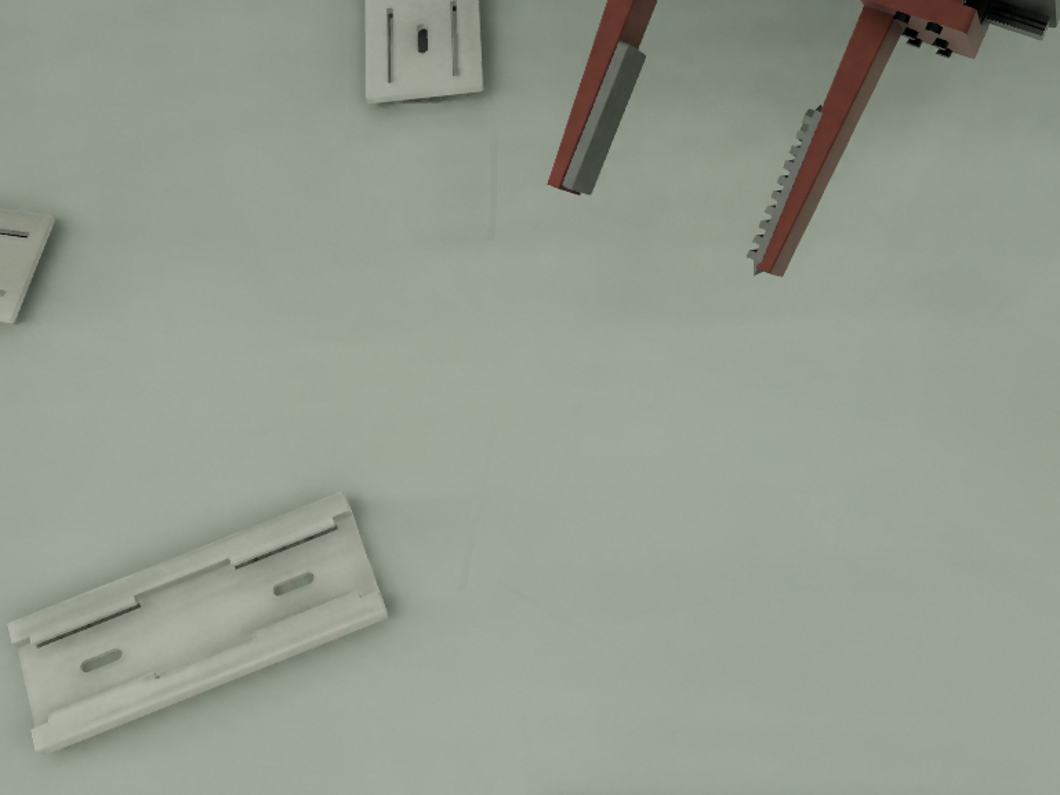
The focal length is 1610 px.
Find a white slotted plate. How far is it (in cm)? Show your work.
Pixel: (224, 641)
Endpoints: (26, 689), (365, 553)
Span in the image = sqrt((365 - 26)^2 + (689 - 553)^2) = 365 px
Actual span ≈ 10.7 cm
Distance from the camera = focal length * actual span / span in the image = 1610 * 10.7 / 365 = 47.2 cm
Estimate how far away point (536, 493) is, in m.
0.483
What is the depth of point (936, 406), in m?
0.479
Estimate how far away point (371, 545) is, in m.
0.482
